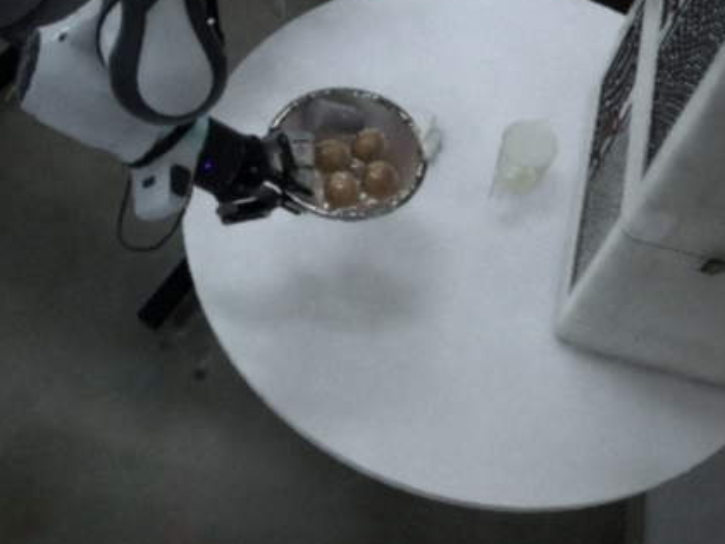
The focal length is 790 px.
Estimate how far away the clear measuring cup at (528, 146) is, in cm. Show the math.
True size ≈ 10.8 cm
Edges: (518, 194), (535, 120)
Apparent size = √((535 - 518)² + (194 - 120)²) = 76 px
Distance = focal length × true size / apparent size = 790 × 10.8 / 76 = 112.3 cm
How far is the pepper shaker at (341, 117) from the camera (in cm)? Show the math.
True size ≈ 7.4 cm
Edges: (306, 115), (364, 119)
Apparent size = √((364 - 306)² + (119 - 115)²) = 58 px
Distance = focal length × true size / apparent size = 790 × 7.4 / 58 = 100.8 cm
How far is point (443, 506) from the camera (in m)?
1.67
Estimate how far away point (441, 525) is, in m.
1.65
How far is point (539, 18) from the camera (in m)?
1.37
